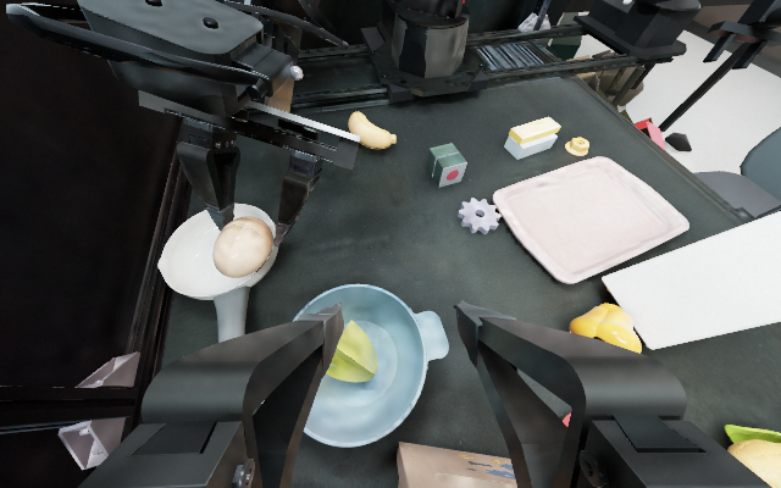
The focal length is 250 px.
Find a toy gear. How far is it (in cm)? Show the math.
Pixel: (470, 211)
Edges: (461, 205), (496, 227)
Size in pixels = √((496 − 461)² + (227 − 205)²) = 41 px
Real size ≈ 5.3 cm
Depth = focal length × real size ÷ size in pixels = 250 × 5.3 ÷ 41 = 32.3 cm
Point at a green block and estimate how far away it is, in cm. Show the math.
Pixel: (448, 176)
Edges: (433, 174), (465, 166)
Size in pixels = √((465 − 433)² + (174 − 166)²) = 33 px
Real size ≈ 4.5 cm
Depth = focal length × real size ÷ size in pixels = 250 × 4.5 ÷ 33 = 34.1 cm
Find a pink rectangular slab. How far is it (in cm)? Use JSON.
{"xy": [599, 229], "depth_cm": 32.8}
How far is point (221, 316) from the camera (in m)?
0.234
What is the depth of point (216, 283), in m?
0.282
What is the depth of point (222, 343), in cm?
6.9
